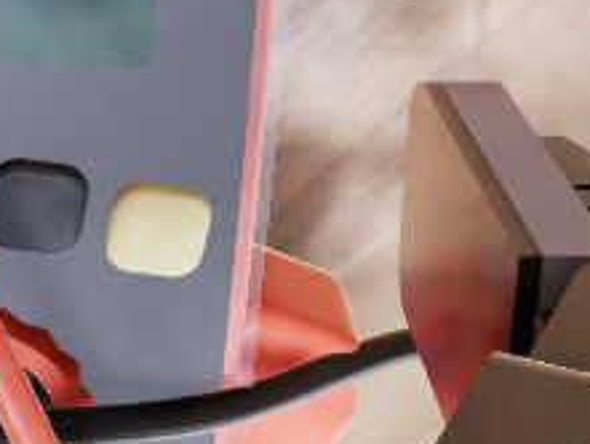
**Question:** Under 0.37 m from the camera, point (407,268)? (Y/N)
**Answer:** Y

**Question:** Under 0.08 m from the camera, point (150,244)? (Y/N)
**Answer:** N

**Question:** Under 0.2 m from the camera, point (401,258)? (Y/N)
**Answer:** Y

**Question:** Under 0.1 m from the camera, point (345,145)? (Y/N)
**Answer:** N

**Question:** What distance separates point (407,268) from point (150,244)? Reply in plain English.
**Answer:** ~0.023 m

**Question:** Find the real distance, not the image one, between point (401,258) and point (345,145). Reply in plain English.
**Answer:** I'd say 0.042 m.

